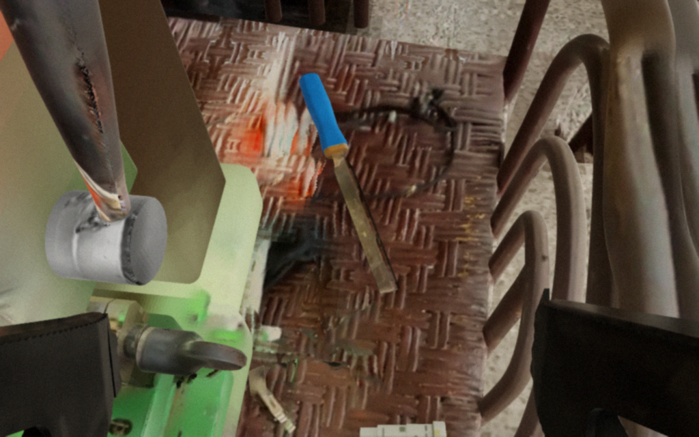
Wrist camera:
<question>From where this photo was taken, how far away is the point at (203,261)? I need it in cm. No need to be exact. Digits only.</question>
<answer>41</answer>
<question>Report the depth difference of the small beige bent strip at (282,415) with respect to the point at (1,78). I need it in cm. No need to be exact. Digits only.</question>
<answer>22</answer>
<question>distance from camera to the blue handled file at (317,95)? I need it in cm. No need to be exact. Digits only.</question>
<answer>53</answer>
